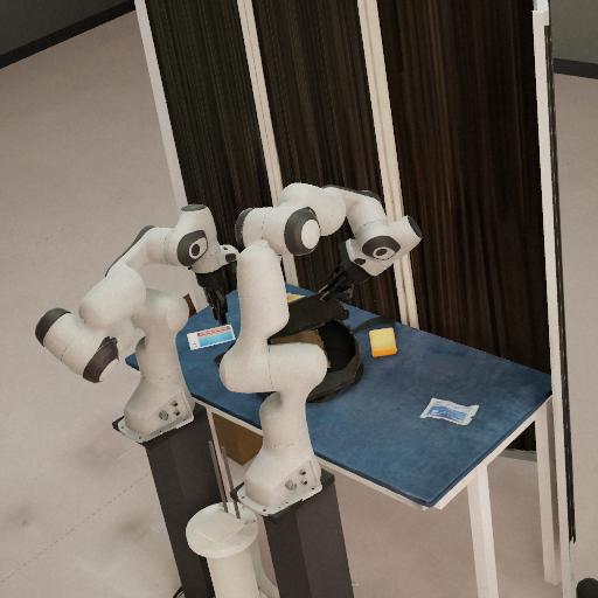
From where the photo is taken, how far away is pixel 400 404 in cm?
328.7

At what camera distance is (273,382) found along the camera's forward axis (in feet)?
9.382

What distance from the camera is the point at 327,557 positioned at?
3.150m

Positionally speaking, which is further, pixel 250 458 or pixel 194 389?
pixel 250 458

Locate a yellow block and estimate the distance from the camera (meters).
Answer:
(381, 346), 3.495 meters

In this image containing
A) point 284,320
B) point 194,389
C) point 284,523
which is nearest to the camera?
point 284,320

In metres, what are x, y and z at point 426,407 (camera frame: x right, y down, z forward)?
(0.342, 0.289, 3.260)

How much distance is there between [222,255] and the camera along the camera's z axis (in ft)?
10.597

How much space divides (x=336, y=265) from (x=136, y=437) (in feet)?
2.356

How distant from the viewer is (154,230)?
316.6 cm

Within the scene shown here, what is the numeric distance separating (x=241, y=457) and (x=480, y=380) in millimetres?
1255

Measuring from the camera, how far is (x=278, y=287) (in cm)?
280.4

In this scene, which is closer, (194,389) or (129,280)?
(129,280)

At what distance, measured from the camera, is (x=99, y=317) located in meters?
2.887

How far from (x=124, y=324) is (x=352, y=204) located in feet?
2.160

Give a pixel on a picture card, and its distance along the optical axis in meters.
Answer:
[194, 339], 3.728 meters

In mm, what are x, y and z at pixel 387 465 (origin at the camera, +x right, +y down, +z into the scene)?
(222, 419, 3075)

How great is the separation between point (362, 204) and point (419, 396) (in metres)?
0.553

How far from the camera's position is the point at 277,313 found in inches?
110.77
